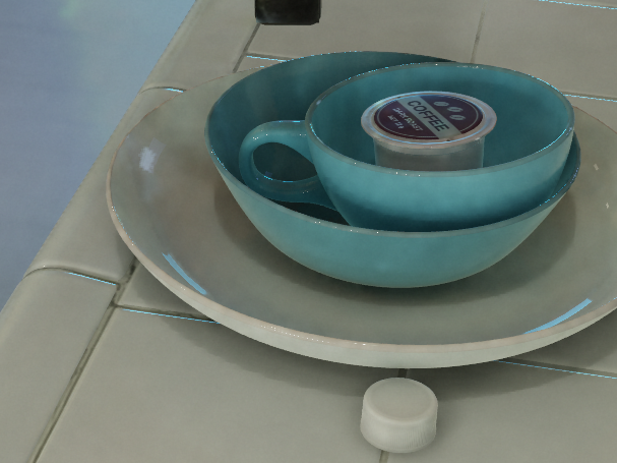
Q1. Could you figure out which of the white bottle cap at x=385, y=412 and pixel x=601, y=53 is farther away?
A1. pixel x=601, y=53

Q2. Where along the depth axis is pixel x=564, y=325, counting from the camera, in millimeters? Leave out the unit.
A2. 534

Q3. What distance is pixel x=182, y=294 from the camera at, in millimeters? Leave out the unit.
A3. 545

